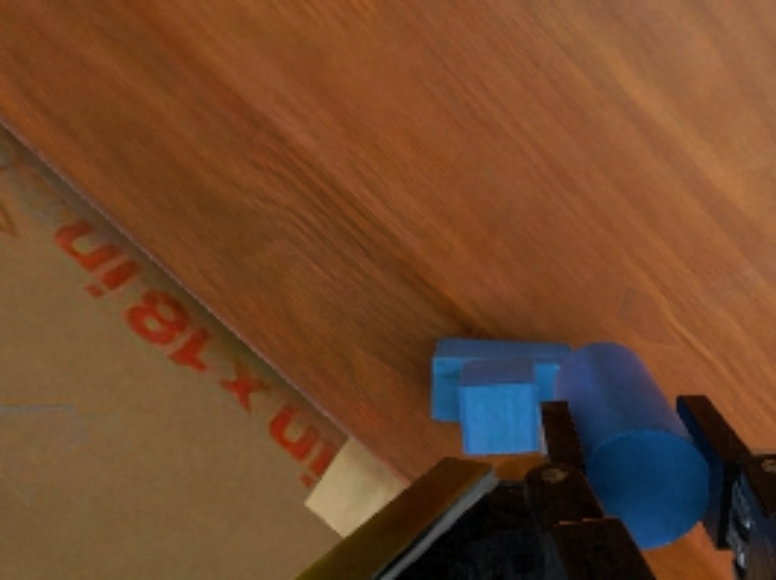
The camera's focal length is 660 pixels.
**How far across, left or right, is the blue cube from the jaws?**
Something like 1.0 inches to the left.

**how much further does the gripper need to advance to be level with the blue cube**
2.9 inches.

